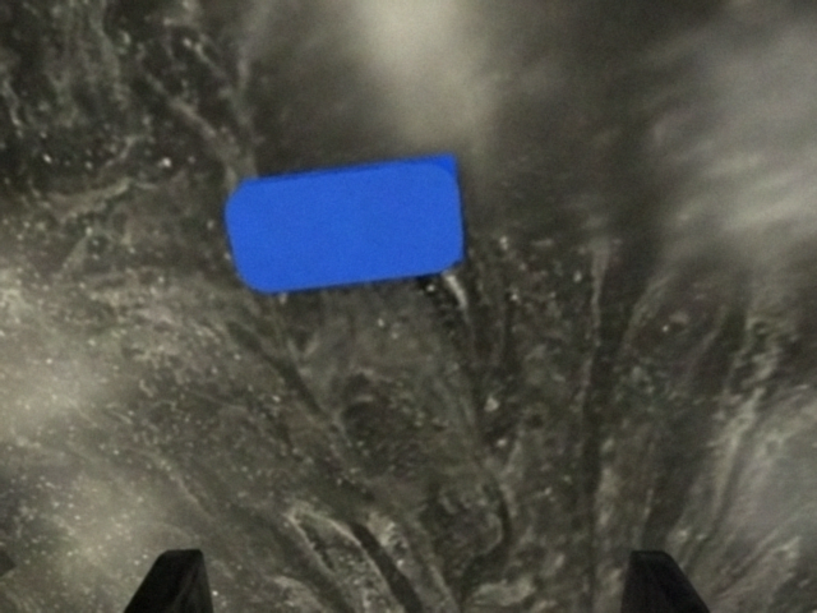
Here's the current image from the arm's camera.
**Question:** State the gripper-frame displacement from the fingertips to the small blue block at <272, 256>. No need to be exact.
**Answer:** Left: 4 cm, up: 6 cm and forward: 3 cm

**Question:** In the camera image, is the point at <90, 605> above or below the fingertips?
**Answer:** Below

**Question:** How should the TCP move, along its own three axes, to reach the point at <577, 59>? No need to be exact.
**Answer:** Right: 6 cm, up: 12 cm and forward: 9 cm

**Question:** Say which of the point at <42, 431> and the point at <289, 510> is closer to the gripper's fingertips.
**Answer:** The point at <289, 510>

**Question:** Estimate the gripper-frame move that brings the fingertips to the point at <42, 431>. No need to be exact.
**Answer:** Left: 16 cm, down: 3 cm and forward: 9 cm

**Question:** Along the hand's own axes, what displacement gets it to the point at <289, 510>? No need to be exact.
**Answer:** Left: 6 cm, down: 7 cm and forward: 9 cm

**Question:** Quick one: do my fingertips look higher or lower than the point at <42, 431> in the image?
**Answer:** Lower

